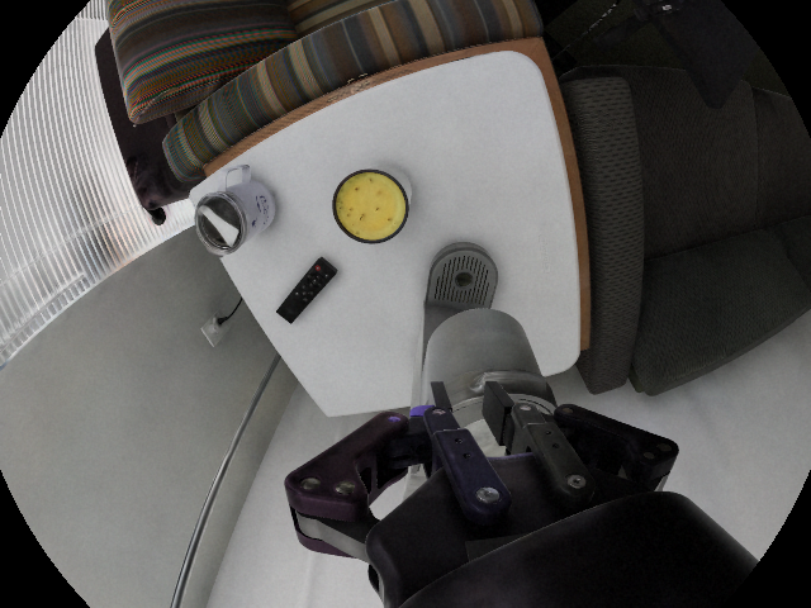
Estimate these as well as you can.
In which direction and by how much should the end effector translate sideways to align with the tumbler mug seen at (259, 219)? (in centimetres) Estimate: 24.2 cm left.
In which direction and by how much should the end effector translate sideways to align with the dark cylindrical container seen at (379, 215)? (in centimetres) Estimate: 6.2 cm left.
In which direction and by how much should the end effector translate sideways to align with the black remote control? (in centimetres) Estimate: 19.6 cm left.
In which direction and by how much should the end effector translate sideways to align with the spot at pixel (342, 318)? (in centimetres) Estimate: 14.5 cm left.
